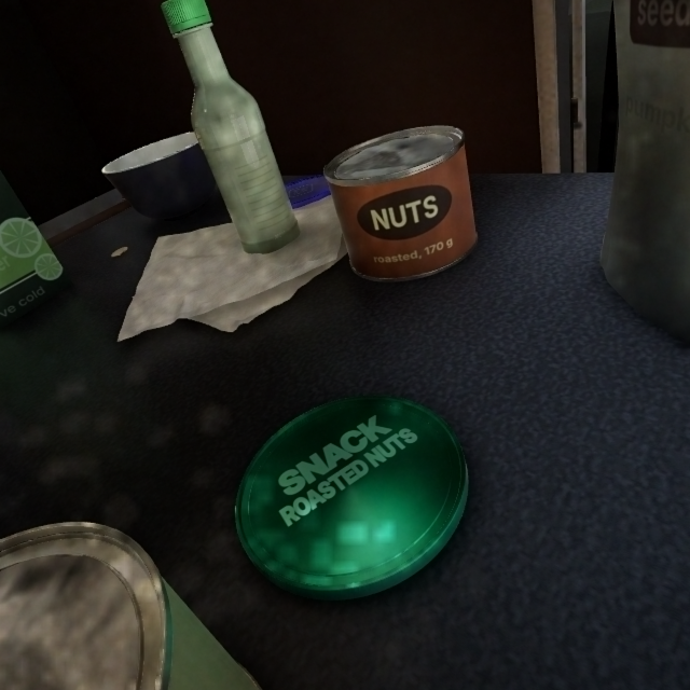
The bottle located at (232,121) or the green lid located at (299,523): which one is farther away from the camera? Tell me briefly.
The bottle is further away.
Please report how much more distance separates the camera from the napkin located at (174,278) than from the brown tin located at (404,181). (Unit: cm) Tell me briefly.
The napkin located at (174,278) is 11.3 centimeters farther back.
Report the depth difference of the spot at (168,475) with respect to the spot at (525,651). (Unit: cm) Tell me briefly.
Approximately 9.0 centimeters.
